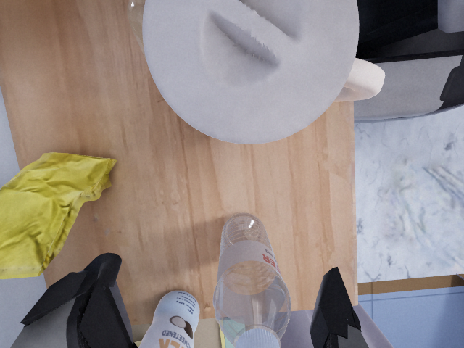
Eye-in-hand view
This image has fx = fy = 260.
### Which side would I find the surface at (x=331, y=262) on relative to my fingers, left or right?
Right.

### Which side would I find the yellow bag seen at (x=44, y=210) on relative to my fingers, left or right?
Left.

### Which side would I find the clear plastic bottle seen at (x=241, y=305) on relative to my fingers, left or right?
Right.

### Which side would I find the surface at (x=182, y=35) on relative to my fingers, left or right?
Left.

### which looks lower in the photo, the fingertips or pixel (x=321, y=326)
Pixel (x=321, y=326).

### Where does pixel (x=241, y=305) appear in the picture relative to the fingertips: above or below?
Below.

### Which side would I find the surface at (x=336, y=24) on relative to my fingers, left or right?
Right.

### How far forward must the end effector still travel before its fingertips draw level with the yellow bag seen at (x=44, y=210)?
12.5 centimeters.

